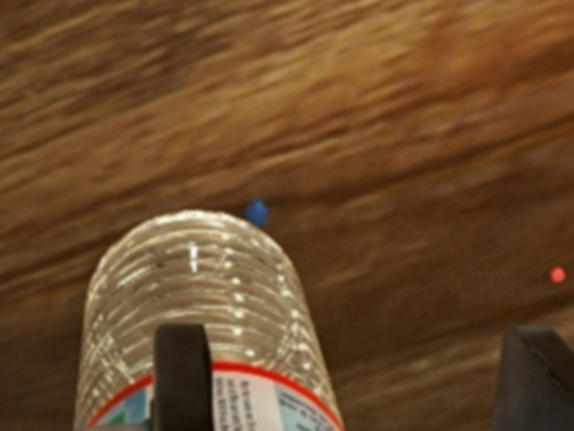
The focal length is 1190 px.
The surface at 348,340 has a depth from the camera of 36.3 centimetres.
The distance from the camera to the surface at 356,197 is 34.6 centimetres.
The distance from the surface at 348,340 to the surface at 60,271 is 8.9 centimetres.
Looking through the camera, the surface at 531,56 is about 33.7 centimetres away.
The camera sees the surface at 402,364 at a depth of 36.8 centimetres.
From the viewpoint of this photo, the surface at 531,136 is 34.6 centimetres away.
